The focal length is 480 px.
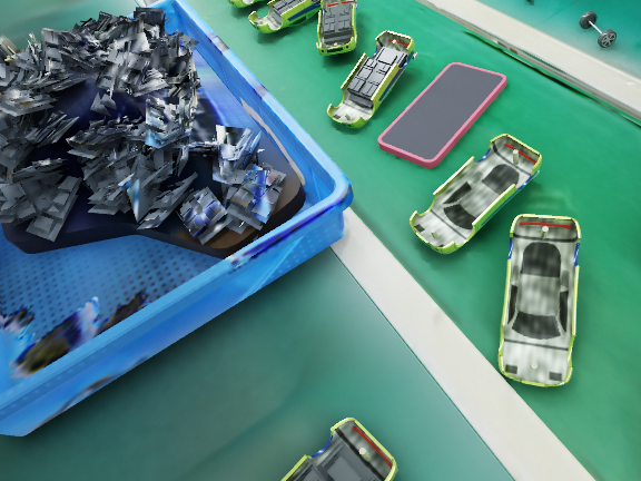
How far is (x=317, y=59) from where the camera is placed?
0.708 metres

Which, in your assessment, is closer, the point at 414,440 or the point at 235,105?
the point at 414,440

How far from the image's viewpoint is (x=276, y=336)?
443 millimetres

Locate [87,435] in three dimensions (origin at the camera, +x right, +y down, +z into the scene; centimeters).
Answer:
(-20.4, 17.1, 43.6)

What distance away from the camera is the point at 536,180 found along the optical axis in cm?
47.6

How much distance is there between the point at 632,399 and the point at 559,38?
45.4 cm

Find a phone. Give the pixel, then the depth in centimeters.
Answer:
(444,110), 55.9 centimeters

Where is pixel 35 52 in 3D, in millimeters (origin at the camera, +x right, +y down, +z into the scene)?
(-329, -218, 581)

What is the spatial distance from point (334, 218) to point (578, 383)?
0.815 ft

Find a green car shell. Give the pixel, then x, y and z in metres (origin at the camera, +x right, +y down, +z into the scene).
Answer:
(539, 287), at (0.190, 0.041, 0.402)

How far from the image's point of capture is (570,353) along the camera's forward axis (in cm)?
36.3

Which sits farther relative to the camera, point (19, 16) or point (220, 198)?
point (19, 16)

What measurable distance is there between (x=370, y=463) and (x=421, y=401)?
6.2 centimetres

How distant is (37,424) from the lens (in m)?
0.450

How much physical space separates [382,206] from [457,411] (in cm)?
22.8

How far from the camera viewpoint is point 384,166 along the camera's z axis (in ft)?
1.787

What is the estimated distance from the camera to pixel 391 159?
0.548 meters

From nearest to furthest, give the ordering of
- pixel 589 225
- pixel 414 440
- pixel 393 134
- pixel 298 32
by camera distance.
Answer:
pixel 414 440, pixel 589 225, pixel 393 134, pixel 298 32

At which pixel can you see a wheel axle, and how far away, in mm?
(608, 36), 542 mm

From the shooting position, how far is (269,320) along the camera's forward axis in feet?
1.494
